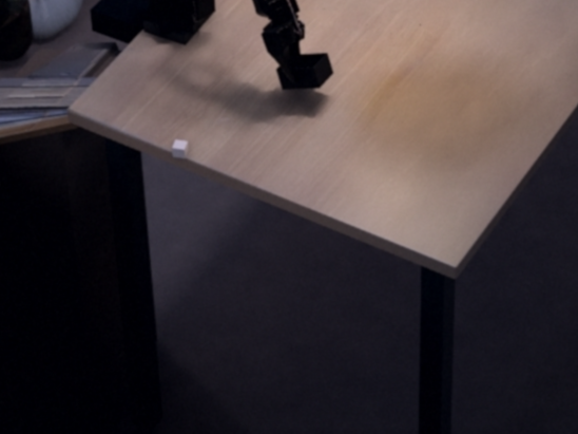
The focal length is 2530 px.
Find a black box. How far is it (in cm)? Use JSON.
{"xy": [313, 70], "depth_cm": 391.8}
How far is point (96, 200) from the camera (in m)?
4.226
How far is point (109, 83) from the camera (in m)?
4.023
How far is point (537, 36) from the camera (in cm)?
408.0
